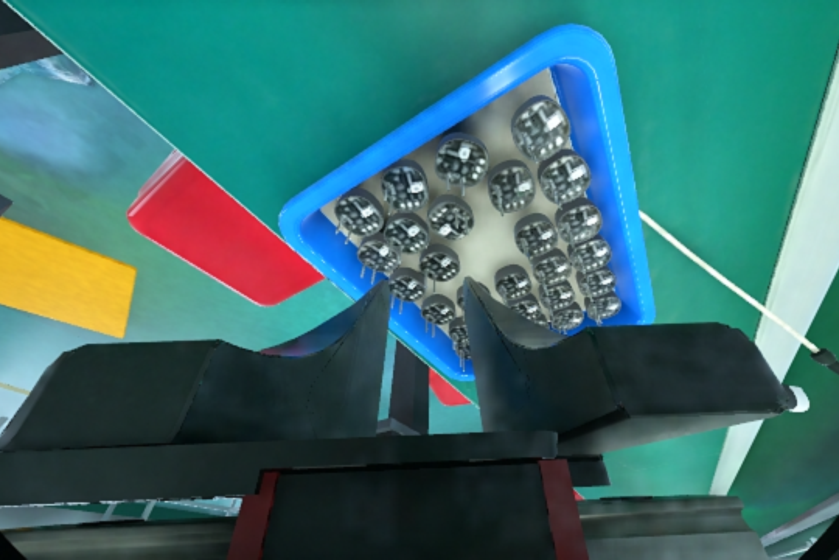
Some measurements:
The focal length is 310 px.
With the gripper as reference, the spot at (213, 58) sits to the left.
Among the spot at (676, 154) and the round grey module seen at (434, 268), the end effector's fingertips are closer to the round grey module seen at (434, 268).
Measured from the fingertips, the spot at (668, 184) is 156 millimetres away.
Measured along the approach axis, the fingertips are short of the spot at (213, 58) by 77 millimetres.
